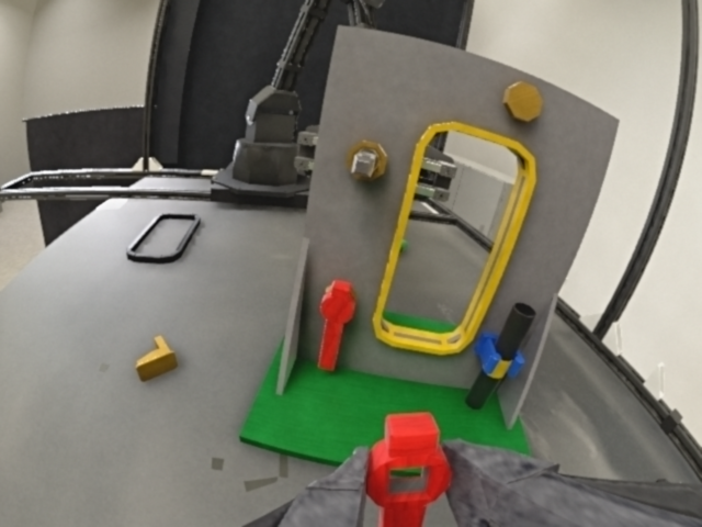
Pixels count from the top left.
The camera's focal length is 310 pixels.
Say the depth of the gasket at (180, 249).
Maybe 335 millimetres.
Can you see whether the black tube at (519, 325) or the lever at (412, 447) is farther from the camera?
The black tube.
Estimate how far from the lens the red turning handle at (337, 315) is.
Maybe 187 millimetres.
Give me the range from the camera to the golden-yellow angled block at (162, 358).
Roughly 186 millimetres from the viewpoint.
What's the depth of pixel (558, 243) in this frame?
Around 165 millimetres.
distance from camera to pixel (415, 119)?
Approximately 148 millimetres.
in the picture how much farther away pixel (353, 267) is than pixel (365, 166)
by 56 millimetres
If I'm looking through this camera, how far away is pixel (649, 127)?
It's roughly 858 millimetres from the lens.
